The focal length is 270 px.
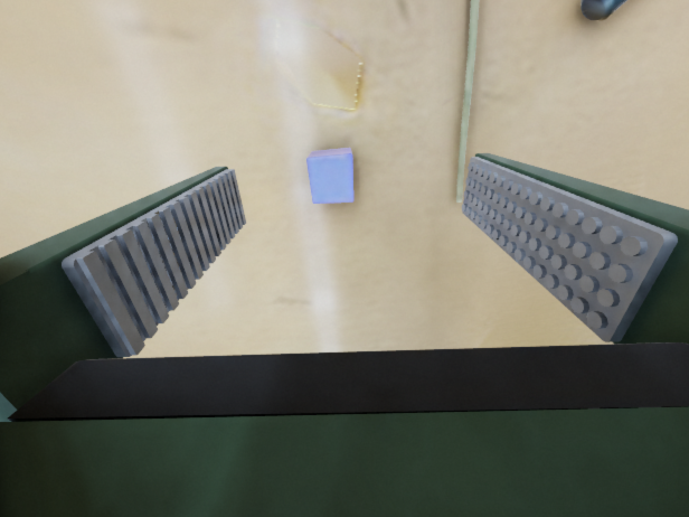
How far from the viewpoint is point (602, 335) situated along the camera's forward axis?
2.02 inches

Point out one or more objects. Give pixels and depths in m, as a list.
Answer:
- purple cube [336, 165]: 0.159 m

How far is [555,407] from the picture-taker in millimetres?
19

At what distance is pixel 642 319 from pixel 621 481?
0.046m

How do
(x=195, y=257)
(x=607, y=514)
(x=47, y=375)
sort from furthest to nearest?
1. (x=195, y=257)
2. (x=47, y=375)
3. (x=607, y=514)

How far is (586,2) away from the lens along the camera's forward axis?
0.456ft

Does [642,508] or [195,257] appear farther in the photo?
[195,257]

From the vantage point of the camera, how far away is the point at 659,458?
16 mm

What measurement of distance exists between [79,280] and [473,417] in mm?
56

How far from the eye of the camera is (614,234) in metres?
0.046

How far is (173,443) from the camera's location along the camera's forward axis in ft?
0.057

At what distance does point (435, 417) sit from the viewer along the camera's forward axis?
18 millimetres

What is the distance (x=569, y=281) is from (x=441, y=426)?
0.057 meters

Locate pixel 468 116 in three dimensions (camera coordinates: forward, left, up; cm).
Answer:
(16.7, -7.8, 9.1)

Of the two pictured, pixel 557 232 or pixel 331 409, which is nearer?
pixel 331 409

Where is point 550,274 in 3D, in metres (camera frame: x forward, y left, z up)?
(0.062, -0.046, -0.003)

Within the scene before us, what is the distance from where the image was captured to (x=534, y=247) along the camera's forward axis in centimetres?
6.6

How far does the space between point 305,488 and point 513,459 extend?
0.038ft
